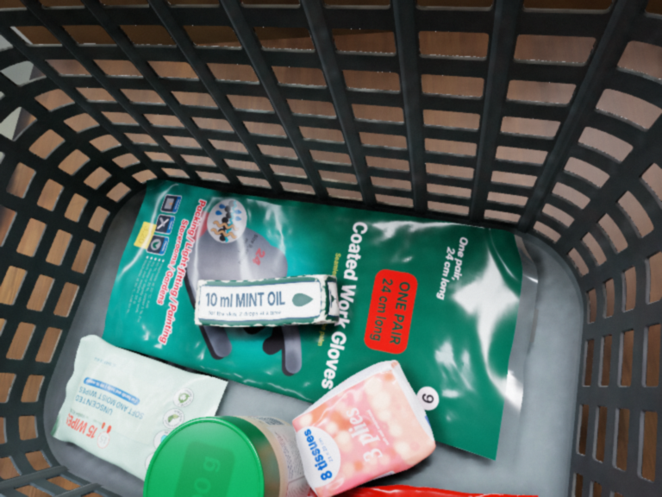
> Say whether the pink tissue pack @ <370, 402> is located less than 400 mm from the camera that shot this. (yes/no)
Yes
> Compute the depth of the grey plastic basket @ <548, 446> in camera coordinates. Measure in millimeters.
Maybe 264 mm.
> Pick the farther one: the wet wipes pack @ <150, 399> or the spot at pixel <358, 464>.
I'd go with the wet wipes pack @ <150, 399>.
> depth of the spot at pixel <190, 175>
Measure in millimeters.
About 353 mm.
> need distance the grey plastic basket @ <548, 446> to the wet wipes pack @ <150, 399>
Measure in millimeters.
It comes to 257 mm.
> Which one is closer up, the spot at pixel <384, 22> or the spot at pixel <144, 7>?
Closer: the spot at pixel <384, 22>
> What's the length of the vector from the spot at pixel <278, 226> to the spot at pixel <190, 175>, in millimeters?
I'd say 88 mm.
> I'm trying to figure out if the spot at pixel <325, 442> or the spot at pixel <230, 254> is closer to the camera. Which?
Going with the spot at pixel <325, 442>.
